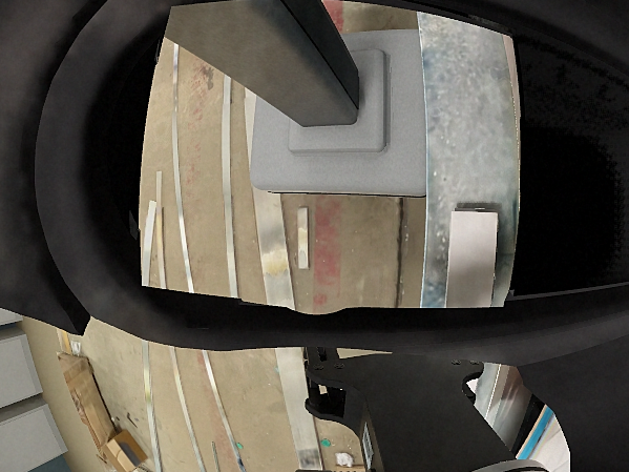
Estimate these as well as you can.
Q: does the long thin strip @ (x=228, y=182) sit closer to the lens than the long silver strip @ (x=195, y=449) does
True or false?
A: True
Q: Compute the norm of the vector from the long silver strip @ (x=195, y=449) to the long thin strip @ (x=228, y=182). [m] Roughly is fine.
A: They're about 1.65 m apart.
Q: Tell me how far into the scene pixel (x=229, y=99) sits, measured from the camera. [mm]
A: Somewhere near 1241 mm.
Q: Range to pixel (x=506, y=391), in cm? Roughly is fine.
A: Close to 21 cm.
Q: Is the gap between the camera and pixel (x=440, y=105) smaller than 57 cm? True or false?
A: True
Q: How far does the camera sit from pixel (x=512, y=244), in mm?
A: About 230 mm from the camera.
